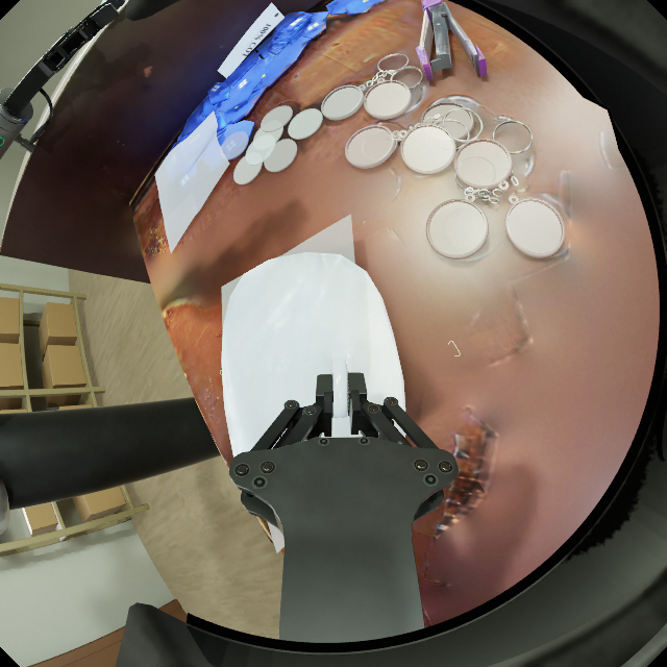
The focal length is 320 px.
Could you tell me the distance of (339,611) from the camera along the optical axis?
0.218 feet

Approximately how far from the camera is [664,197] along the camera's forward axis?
0.8 cm

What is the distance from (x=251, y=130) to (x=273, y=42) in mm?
157

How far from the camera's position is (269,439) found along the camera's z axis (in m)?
0.129

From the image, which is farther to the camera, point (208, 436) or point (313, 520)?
point (208, 436)

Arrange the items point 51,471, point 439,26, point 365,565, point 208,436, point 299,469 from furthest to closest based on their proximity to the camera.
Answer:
point 208,436, point 51,471, point 439,26, point 299,469, point 365,565

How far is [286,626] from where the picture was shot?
6.1 cm

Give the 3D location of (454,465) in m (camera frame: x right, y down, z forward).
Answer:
(0.048, 0.053, 0.112)

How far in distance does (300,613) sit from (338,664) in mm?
86

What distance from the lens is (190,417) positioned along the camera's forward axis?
1.625 ft

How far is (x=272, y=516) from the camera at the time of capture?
11.4 cm

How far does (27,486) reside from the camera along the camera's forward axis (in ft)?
0.716

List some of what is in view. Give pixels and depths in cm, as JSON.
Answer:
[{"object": "thin translucent sheet", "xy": [189, 168], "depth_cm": 31.0}, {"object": "keychain", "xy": [466, 226], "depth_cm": 17.9}]

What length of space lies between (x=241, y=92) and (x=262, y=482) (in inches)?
15.47

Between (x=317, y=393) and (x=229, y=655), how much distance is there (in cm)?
14.6

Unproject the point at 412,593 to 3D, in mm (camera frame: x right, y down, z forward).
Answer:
(24, 78, 70)

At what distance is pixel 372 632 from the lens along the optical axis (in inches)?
2.37

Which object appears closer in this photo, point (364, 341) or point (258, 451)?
point (258, 451)
